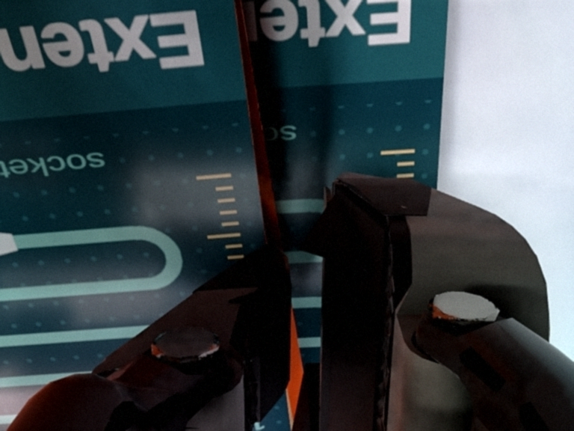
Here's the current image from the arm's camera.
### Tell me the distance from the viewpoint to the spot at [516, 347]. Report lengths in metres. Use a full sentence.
The spot at [516, 347] has a depth from the camera of 0.067 m.

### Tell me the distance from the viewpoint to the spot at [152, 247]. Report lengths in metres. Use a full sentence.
The spot at [152, 247] has a depth from the camera of 0.125 m.

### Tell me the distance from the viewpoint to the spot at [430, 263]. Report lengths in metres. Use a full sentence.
The spot at [430, 263] has a depth from the camera of 0.085 m.

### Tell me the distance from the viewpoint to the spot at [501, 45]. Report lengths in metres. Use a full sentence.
The spot at [501, 45] has a depth from the camera of 0.114 m.

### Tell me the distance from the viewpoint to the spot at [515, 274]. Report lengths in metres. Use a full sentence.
The spot at [515, 274] has a depth from the camera of 0.086 m.

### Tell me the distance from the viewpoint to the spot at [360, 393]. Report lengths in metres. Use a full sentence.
The spot at [360, 393] has a depth from the camera of 0.102 m.

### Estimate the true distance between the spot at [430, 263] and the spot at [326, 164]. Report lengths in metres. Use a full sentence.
The segment joining the spot at [430, 263] and the spot at [326, 164] has a length of 0.042 m.

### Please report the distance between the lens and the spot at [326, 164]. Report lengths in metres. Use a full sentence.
The depth at the spot at [326, 164] is 0.123 m.

